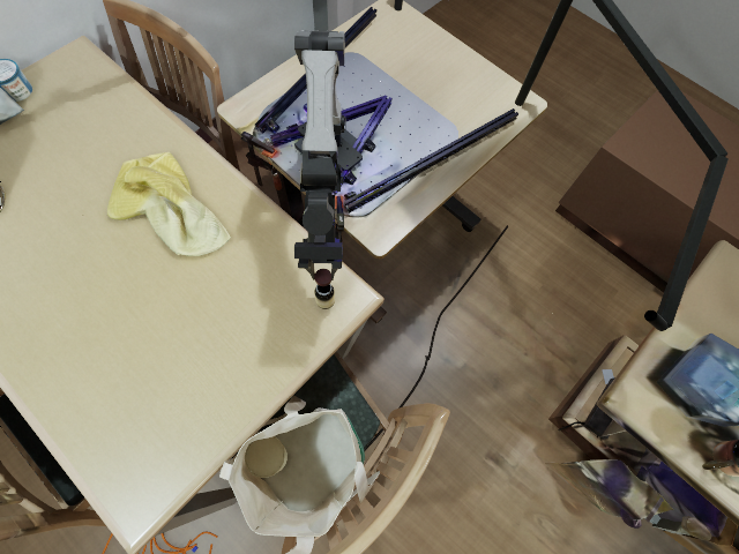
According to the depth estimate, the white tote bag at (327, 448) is 129 cm from the camera.
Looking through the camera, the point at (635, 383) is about 141 cm away.
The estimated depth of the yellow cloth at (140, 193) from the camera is 119 cm.
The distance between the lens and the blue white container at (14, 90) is 131 cm.
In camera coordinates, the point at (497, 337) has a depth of 192 cm.
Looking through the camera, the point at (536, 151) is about 231 cm away.
